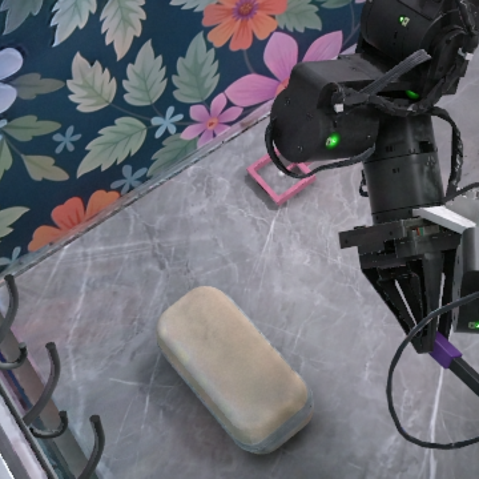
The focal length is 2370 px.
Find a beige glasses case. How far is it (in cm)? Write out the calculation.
Position in the image: (254, 398)
Endpoints: (199, 397), (268, 340)
Apparent span = sqrt((268 - 199)**2 + (397 - 340)**2) = 89 px
True span ~ 7.6 cm
Distance from the camera = focal length * true span / apparent span = 2370 * 7.6 / 89 = 202.4 cm
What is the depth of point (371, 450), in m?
1.938
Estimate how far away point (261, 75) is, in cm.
228.8
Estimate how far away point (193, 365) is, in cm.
200.1
